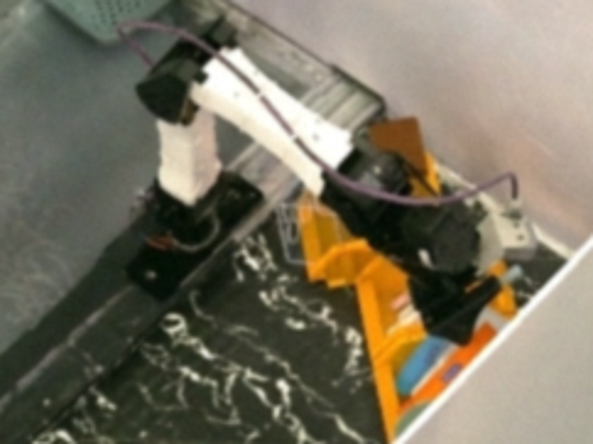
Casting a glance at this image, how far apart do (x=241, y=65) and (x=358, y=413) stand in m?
0.48

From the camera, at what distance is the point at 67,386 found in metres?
2.43

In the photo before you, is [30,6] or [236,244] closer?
[236,244]

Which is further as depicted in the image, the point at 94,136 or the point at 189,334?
the point at 94,136

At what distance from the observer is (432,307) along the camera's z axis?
218.8 centimetres

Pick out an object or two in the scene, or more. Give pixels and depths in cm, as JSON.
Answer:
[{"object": "blue toothpaste tube", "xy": [432, 354], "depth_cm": 229.4}]

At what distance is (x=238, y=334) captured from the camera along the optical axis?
2.44 m

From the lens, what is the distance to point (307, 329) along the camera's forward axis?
242.8 cm

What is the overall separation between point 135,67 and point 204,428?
58.0cm

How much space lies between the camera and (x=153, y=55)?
8.903 ft

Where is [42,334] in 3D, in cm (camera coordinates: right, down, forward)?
(-32.0, 14.2, 247.7)

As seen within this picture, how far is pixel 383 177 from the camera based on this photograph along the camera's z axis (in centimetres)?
209.0

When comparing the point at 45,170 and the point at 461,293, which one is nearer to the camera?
the point at 461,293

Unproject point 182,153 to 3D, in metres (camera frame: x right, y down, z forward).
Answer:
(-0.133, -0.080, 2.295)

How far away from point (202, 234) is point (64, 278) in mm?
192

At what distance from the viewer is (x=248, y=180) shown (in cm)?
257.7

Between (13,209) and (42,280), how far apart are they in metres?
0.13

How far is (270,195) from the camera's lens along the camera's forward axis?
2.56m
